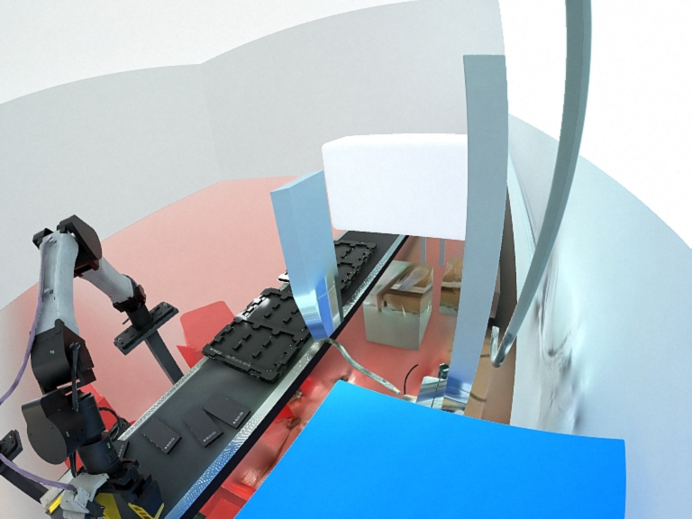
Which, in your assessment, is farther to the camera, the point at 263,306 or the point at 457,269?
the point at 457,269

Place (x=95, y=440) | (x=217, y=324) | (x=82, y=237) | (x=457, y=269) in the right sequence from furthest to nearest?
(x=457, y=269)
(x=217, y=324)
(x=82, y=237)
(x=95, y=440)

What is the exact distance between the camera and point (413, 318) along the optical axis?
143.9 cm

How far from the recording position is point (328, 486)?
0.790 feet

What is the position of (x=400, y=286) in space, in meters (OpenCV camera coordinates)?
(0.275, 0.138, 1.496)

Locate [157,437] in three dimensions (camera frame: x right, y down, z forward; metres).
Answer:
(-0.346, 0.326, 0.408)

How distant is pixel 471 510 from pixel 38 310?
54.6cm

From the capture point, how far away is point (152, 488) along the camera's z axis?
25.7 cm

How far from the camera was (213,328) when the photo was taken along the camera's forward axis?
101.6 centimetres

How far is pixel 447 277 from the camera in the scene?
68.50 inches

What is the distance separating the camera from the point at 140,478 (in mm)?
253

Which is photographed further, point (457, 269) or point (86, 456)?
point (457, 269)

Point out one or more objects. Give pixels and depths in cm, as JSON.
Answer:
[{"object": "black tray", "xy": [281, 324], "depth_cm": 68.1}]

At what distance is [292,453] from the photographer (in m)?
0.277

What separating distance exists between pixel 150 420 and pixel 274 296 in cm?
44.8

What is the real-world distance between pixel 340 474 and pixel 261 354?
38.9 cm

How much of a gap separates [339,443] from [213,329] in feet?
2.864

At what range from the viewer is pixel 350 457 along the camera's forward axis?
269 mm
